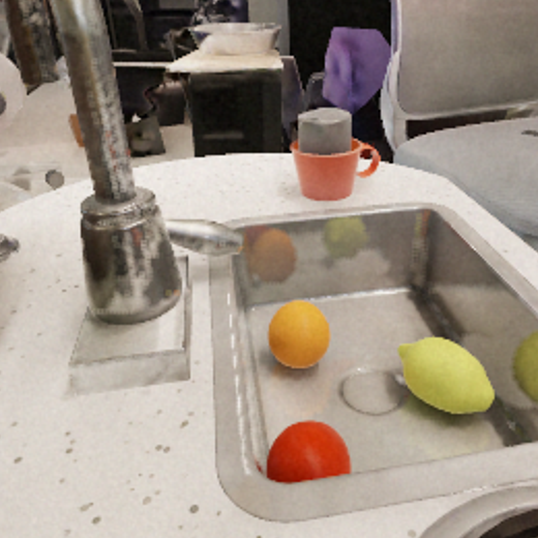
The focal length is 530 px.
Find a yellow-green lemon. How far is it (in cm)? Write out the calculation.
Position in the image: (466, 387)
Edges: (400, 345), (490, 405)
Size in pixels = sqrt((490 - 400)^2 + (405 - 345)^2) = 108 px
Real size: about 6.0 cm
Distance = focal length * real size / size in pixels = 530 * 6.0 / 108 = 29.4 cm
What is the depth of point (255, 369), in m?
0.351
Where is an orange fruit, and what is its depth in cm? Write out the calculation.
Position in the image: (305, 344)
Edges: (276, 312), (321, 357)
Size in pixels = sqrt((321 - 276)^2 + (357 - 312)^2) = 64 px
Real size: about 4.1 cm
Distance = focal length * real size / size in pixels = 530 * 4.1 / 64 = 34.0 cm
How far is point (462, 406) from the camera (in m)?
0.296
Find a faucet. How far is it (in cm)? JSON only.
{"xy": [98, 100], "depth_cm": 22.1}
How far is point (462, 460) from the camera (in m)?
0.199
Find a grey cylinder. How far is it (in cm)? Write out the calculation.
Position in the image: (313, 137)
Edges: (297, 131), (351, 131)
Size in pixels = 351 - 297 = 54 px
Real size: about 4.2 cm
Distance = focal length * real size / size in pixels = 530 * 4.2 / 54 = 41.2 cm
